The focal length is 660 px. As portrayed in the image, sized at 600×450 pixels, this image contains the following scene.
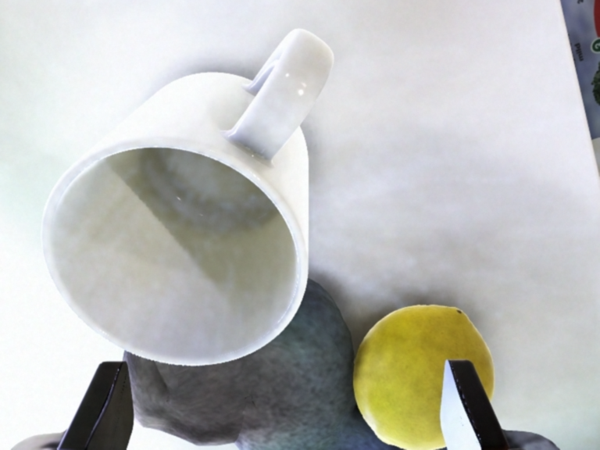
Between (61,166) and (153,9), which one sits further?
(61,166)

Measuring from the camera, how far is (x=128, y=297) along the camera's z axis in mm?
264

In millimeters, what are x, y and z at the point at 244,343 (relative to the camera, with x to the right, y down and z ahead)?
(-21, 44, 246)

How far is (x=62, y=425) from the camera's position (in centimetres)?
42.0

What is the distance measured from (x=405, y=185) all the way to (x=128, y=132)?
14.8 centimetres

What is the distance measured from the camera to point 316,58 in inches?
8.11

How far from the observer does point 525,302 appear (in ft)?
1.132

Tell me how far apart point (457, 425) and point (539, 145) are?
180 mm

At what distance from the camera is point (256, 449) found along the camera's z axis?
1.151 ft

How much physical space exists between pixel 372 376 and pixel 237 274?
0.083 metres

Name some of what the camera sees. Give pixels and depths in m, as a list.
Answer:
- white mug (169, 244): 0.299 m

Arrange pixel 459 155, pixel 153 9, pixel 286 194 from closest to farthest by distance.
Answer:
1. pixel 286 194
2. pixel 153 9
3. pixel 459 155

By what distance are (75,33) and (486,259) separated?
223 mm

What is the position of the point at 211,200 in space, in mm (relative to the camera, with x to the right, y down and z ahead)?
(-43, -12, 321)

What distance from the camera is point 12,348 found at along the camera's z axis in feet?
1.280

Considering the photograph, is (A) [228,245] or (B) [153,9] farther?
(A) [228,245]

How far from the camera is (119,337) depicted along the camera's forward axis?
24.8 cm

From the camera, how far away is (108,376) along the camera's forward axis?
0.543 feet
